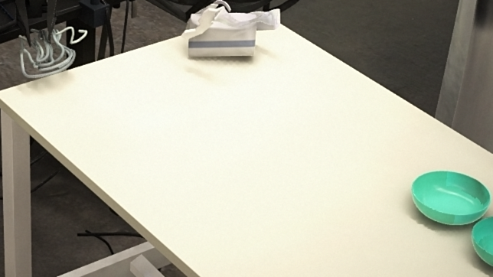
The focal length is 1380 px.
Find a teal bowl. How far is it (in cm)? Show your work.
Position in the image: (433, 200)
Opposite edges: (412, 197), (490, 197)
Span in the image = 490 - 412 = 78 px
True span ≈ 15.4 cm
Depth = focal length * true span / span in the image = 1380 * 15.4 / 78 = 272.5 cm
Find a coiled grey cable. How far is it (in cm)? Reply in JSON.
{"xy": [36, 65], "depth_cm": 308.3}
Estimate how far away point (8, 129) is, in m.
3.064
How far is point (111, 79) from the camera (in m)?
3.141
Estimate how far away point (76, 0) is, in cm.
349.3
